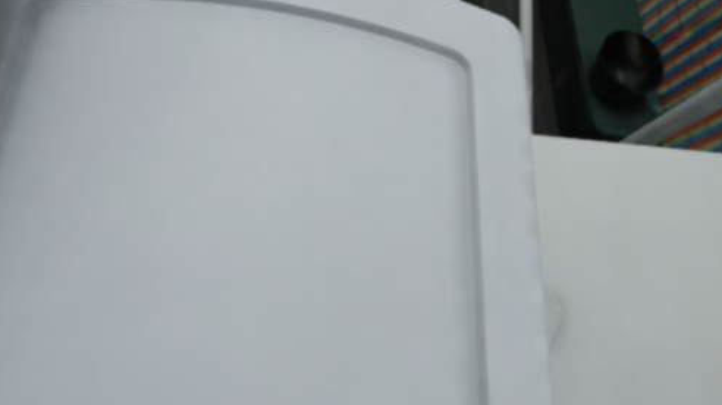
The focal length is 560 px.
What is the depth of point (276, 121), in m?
0.169
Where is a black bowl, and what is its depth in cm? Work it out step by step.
Pixel: (640, 62)
Edges: (598, 52), (660, 83)
Size in pixels = √((660 - 598)² + (83 - 52)²) = 69 px
Actual size ≈ 14.4 cm
Depth = focal length × actual size / size in pixels = 560 × 14.4 / 69 = 116.9 cm
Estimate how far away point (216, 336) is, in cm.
14.4
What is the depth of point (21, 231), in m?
0.144
